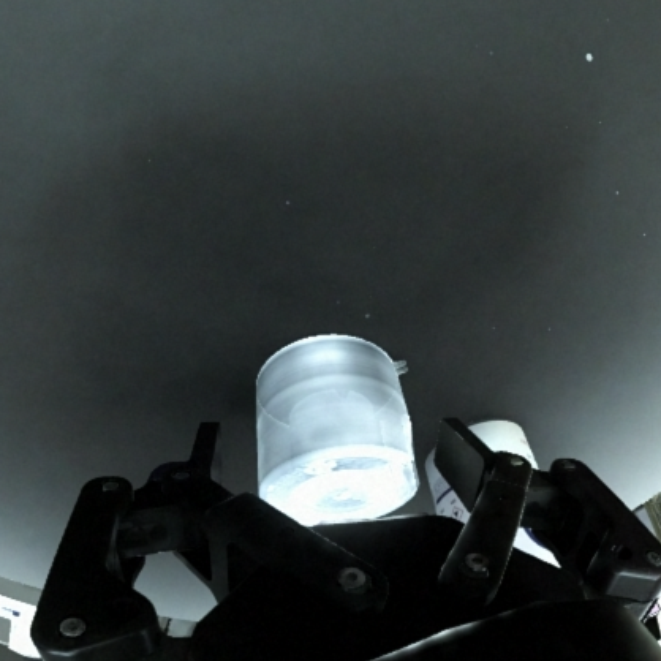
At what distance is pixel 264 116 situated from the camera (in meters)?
0.101

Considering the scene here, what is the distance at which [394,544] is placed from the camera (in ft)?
0.268

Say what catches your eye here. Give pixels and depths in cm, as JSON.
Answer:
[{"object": "clear cylindrical container", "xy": [320, 457], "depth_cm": 11.8}]

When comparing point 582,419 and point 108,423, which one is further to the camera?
point 582,419

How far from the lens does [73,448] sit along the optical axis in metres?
0.182

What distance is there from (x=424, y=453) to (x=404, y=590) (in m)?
0.155

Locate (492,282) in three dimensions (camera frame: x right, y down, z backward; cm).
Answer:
(6.0, -1.9, -14.7)

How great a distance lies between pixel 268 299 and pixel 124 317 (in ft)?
0.172

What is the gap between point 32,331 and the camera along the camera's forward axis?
0.132 metres

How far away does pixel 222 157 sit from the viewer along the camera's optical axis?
10.7cm

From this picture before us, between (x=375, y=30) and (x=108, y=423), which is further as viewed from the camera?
(x=108, y=423)

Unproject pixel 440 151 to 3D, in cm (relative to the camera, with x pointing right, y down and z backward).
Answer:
(3.3, -5.3, -11.3)

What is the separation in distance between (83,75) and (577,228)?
165 mm

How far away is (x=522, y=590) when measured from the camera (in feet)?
0.217

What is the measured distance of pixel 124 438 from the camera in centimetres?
18.1

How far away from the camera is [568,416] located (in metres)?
0.215

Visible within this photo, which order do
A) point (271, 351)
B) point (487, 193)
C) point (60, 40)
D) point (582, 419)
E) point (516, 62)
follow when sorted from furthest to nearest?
point (582, 419)
point (271, 351)
point (487, 193)
point (516, 62)
point (60, 40)

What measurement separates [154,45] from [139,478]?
0.210 metres
